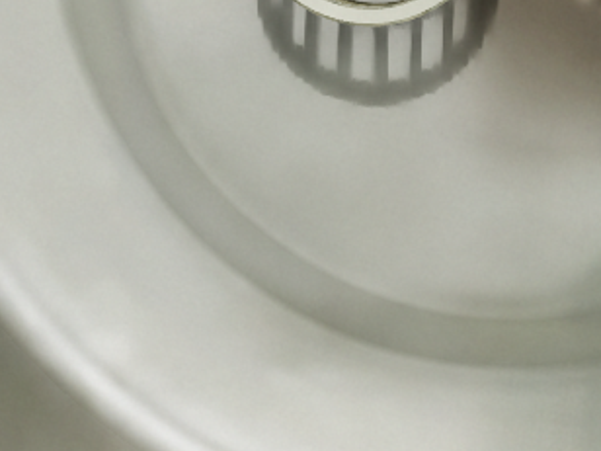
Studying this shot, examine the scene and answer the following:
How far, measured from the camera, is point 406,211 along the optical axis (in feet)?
0.77

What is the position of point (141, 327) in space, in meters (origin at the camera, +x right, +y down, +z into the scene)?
(-0.023, 0.015, 0.246)

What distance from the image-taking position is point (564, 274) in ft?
0.77

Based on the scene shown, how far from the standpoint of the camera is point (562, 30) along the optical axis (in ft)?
0.75

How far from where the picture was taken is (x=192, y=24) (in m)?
0.23

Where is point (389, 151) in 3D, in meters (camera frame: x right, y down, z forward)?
(0.013, -0.010, 0.234)

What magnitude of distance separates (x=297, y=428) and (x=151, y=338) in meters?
0.03

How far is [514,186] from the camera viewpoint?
0.763 feet

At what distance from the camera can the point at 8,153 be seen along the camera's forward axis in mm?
244

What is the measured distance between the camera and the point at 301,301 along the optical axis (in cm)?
24.2

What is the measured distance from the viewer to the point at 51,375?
245 millimetres

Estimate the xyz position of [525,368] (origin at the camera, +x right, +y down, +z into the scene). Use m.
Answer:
(0.033, 0.021, 0.241)

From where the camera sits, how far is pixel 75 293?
246 millimetres
